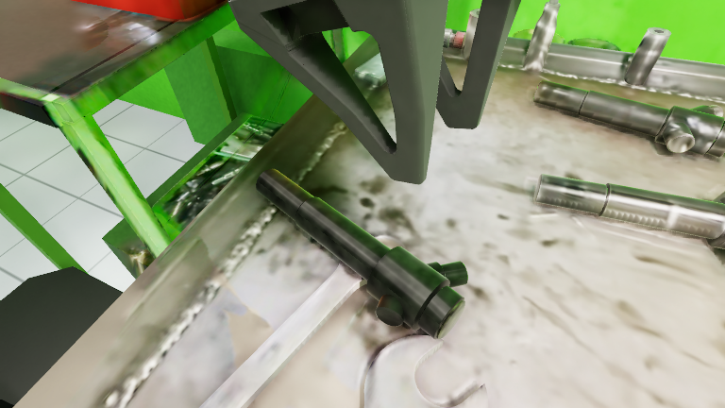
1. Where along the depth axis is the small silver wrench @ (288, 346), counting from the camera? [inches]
Around 8.2 inches.
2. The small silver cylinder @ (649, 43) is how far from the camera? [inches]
Around 14.3 inches.
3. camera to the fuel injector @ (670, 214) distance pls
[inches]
Around 9.7 inches.
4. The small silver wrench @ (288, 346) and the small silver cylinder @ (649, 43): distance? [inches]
Around 16.2 inches.
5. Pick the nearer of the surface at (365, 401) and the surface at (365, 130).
The surface at (365, 130).
